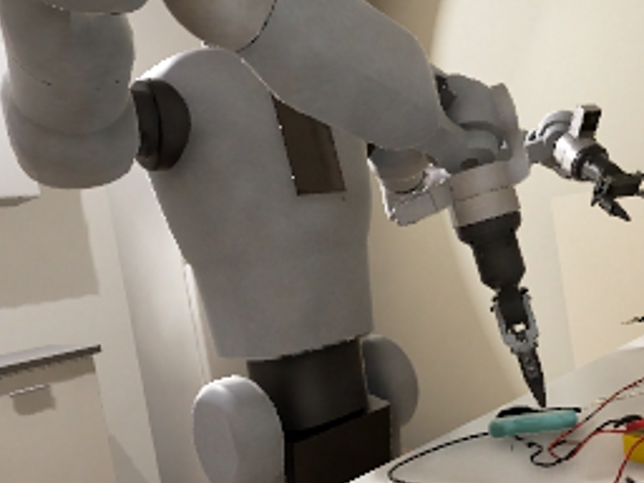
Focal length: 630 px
In this picture, how far from the camera is the point at <8, 114>? Give it in millimeters. Answer: ~660 millimetres
Depth to the teal handle at <521, 423>, please. Give it in millimeters. Answer: ~615 millimetres
Find which of the point at <612, 318> and the point at <26, 162> lies farther from the camera. Answer: the point at <612, 318>
Between the point at <632, 446> and the point at <524, 232>, what's closest to the camera? Answer: the point at <632, 446>
300 millimetres — is the point at <371, 21> closer than that to the camera? Yes or no? Answer: no
